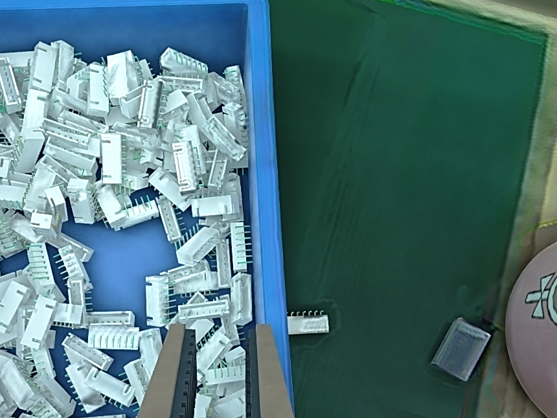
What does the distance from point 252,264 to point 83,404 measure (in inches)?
3.52

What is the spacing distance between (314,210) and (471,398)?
0.104 metres

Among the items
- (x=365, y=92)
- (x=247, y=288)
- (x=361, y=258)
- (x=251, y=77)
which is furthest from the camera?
(x=365, y=92)

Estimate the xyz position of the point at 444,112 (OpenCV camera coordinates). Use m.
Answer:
(0.078, -0.045, 0.277)

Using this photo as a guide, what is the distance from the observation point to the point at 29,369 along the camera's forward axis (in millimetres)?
218

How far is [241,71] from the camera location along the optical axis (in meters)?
0.264

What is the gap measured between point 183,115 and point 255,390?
0.447 ft

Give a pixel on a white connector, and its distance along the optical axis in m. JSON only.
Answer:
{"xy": [188, 186], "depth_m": 0.214}

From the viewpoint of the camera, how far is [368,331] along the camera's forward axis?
24.8cm

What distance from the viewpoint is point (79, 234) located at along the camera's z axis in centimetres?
24.5

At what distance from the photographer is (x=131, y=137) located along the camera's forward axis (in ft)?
0.748

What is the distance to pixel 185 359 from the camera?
144 mm

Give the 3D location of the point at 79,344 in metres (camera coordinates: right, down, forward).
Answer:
(-0.081, 0.055, 0.226)

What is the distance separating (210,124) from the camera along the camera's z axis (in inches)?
9.09

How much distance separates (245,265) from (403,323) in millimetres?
75

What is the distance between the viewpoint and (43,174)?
221mm

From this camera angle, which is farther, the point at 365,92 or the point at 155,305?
the point at 365,92

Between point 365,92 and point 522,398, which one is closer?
point 522,398
